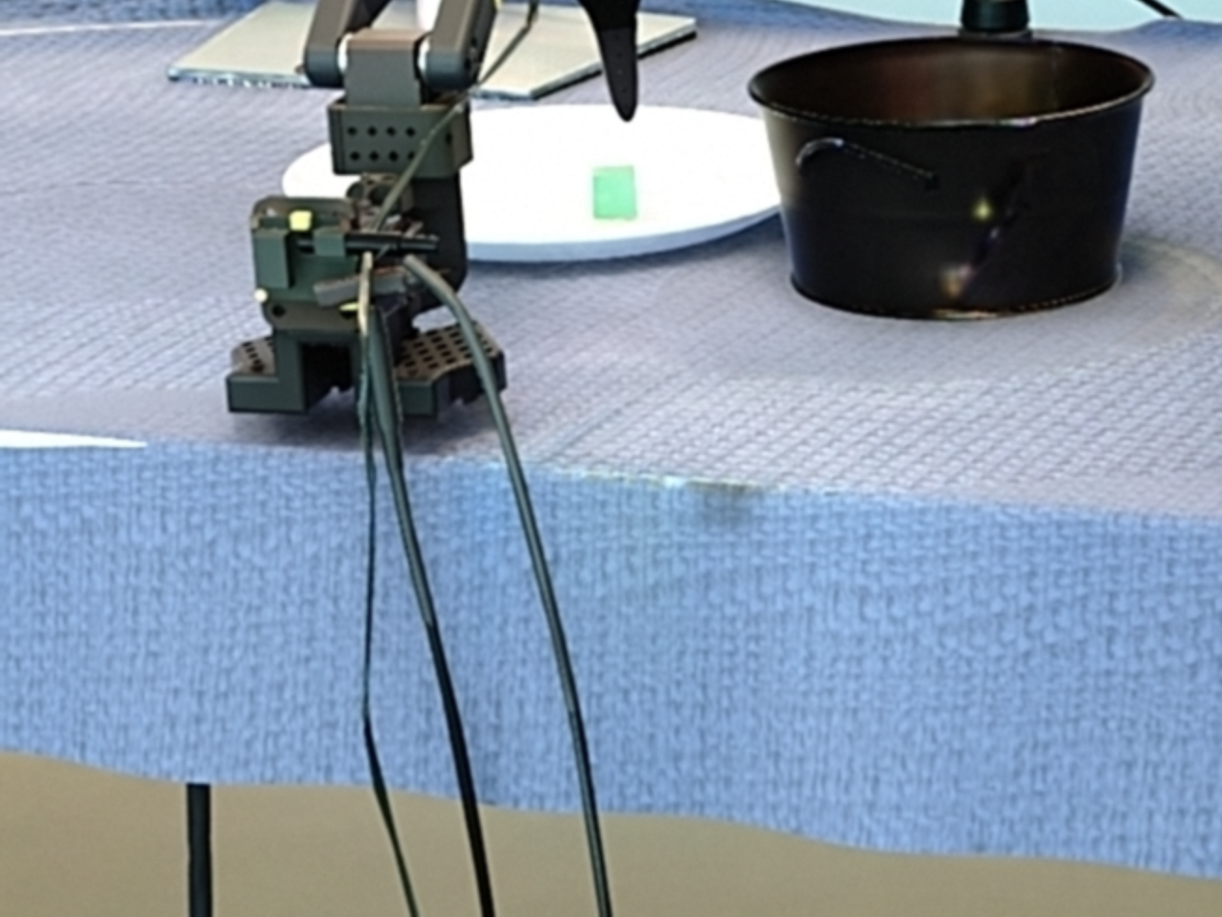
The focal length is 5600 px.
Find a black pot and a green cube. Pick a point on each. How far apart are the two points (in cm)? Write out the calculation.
Black pot: at (987, 145), depth: about 227.2 cm
Green cube: at (612, 191), depth: about 246.8 cm
Offset in the image plane: about 15.7 cm
Depth offset = 246.8 - 227.2 = 19.6 cm
Straight-line distance = sqrt(offset in the image plane^2 + depth offset^2) = sqrt(15.7^2 + 19.6^2) = 25.1 cm
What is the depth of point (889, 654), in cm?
207.3
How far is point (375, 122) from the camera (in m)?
2.19
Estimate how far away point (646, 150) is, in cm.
258.7
